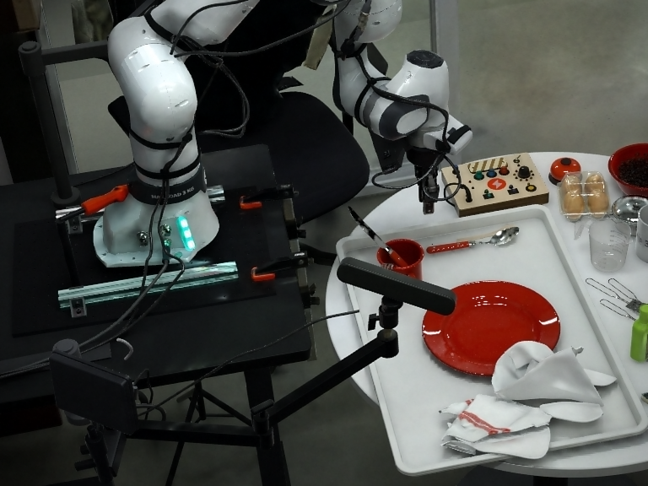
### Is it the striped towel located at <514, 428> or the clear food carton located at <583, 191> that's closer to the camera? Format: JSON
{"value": "striped towel"}

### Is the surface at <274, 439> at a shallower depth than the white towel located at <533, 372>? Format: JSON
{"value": false}

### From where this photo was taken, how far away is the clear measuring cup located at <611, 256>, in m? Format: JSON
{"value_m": 2.78}

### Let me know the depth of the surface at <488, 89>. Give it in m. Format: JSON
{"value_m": 4.62}

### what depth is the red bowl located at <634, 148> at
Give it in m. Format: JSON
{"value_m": 3.04}

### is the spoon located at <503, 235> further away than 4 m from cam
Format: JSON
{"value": false}

